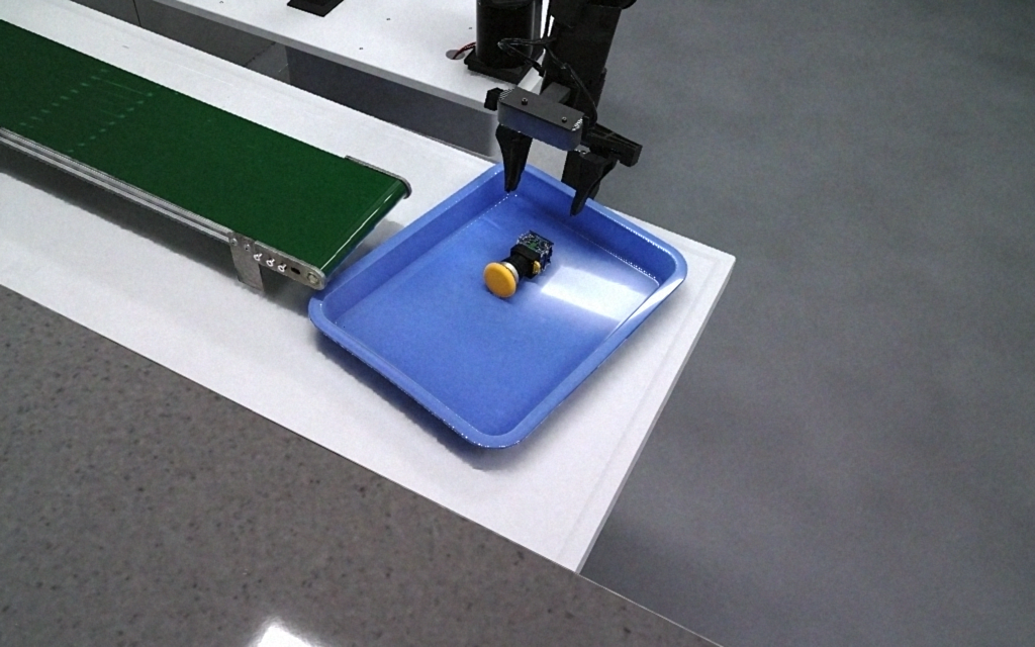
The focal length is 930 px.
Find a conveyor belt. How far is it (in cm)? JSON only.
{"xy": [245, 248], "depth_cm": 87.7}
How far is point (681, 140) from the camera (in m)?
2.353
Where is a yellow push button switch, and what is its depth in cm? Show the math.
Position in the image: (527, 255)
Opposite edges: (491, 291), (546, 239)
Size in the image = sqrt((546 - 491)^2 + (291 - 239)^2) = 76 px
Physical size: about 8.0 cm
Depth = focal length * physical size / size in the image = 930 * 8.0 / 76 = 97.9 cm
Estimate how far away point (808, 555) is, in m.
1.604
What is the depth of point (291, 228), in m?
0.884
